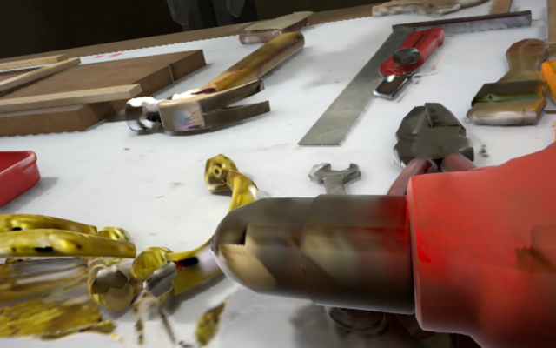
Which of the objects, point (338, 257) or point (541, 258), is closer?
point (541, 258)

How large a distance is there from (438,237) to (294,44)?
1.492ft

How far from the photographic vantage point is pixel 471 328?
0.383 feet

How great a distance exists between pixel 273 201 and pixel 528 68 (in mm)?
284

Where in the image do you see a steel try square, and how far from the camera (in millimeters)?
(334, 119), 336 millimeters

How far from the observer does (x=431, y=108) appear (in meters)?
0.298

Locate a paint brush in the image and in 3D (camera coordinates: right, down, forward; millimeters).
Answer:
(503, 100), at (139, -45, 299)

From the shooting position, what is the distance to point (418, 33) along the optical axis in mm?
491

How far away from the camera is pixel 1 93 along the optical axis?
0.548 metres

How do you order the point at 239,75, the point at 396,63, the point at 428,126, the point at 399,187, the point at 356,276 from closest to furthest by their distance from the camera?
the point at 356,276 < the point at 399,187 < the point at 428,126 < the point at 396,63 < the point at 239,75

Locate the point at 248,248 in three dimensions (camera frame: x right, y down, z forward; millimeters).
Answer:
(-8, 21, 135)

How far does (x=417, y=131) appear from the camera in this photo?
0.273 meters

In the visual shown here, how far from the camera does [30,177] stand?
319 mm

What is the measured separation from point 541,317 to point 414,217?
34 millimetres

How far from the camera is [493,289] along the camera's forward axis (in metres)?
0.107

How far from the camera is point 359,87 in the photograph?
392mm

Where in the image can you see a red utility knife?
(434, 37)

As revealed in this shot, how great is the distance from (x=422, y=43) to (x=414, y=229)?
1.229 feet

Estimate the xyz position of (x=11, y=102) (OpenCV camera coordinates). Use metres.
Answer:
(-0.248, -0.067, 0.452)

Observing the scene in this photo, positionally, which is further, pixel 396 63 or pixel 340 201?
pixel 396 63
